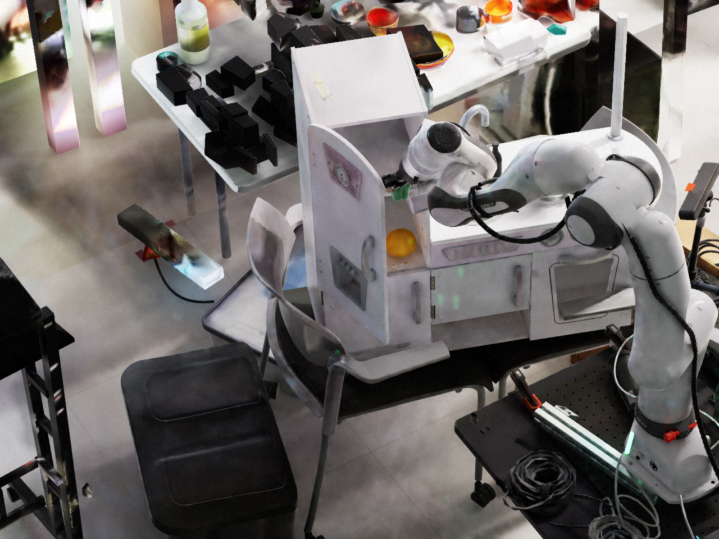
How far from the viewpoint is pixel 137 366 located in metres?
5.290

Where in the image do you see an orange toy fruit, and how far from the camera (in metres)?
(403, 243), 4.801 metres

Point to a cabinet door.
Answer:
(364, 277)

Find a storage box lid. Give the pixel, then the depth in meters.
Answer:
[225, 405], 5.204 meters

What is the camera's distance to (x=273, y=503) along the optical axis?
196.00 inches

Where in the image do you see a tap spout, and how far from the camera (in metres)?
(486, 115), 4.876 metres

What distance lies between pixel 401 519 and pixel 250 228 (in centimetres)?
89.8

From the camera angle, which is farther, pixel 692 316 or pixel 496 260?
pixel 496 260

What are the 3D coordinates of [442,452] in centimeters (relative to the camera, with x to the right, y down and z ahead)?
(21.8, 48.0, 545.0)

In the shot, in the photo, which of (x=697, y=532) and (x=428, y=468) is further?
(x=428, y=468)

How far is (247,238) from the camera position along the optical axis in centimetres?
490.7

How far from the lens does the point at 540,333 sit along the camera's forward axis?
16.513ft

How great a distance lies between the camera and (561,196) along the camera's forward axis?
4.826 meters

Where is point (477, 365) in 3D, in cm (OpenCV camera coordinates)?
(28.8, 23.5, 506.4)

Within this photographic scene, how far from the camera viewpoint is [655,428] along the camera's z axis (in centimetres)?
425.7

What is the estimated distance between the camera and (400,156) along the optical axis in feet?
15.520

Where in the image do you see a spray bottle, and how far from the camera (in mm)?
[198,23], 5581 mm

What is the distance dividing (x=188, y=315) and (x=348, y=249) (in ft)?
4.423

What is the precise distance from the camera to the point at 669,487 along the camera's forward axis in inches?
168.82

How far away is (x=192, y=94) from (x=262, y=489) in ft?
3.640

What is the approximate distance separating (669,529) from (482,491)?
1060 mm

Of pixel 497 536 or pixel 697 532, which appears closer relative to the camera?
pixel 697 532
